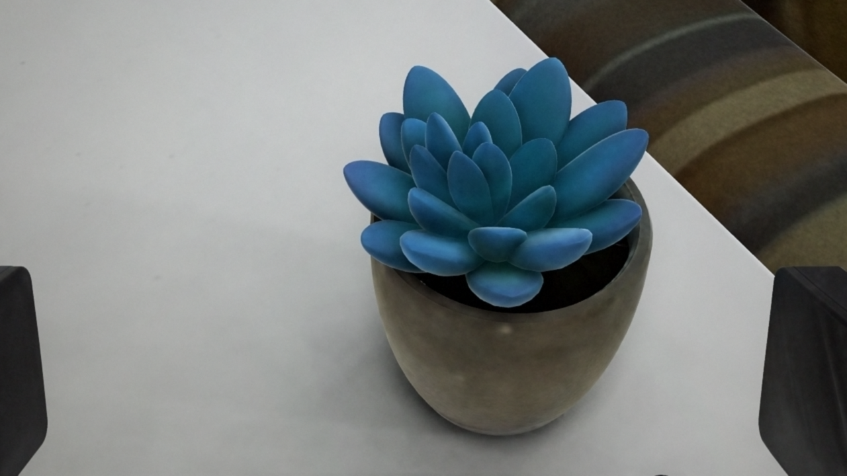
> Would moving the gripper 14 centimetres in its pointing direction leave it still before the blue succulent? True or false?
False.
> What's the sideways correction so the jaws line up with the blue succulent?
Right 2.3 centimetres.
> I need the offset from my fingertips to pixel (x=501, y=9) along my own left/right, up/down and forward/back axes.
Right 3.9 centimetres / up 2.5 centimetres / forward 34.4 centimetres.
> Where does pixel (x=540, y=127) sit relative to the end effector, in its frame, along all three axes?
Right 2.7 centimetres / up 1.1 centimetres / forward 8.7 centimetres.
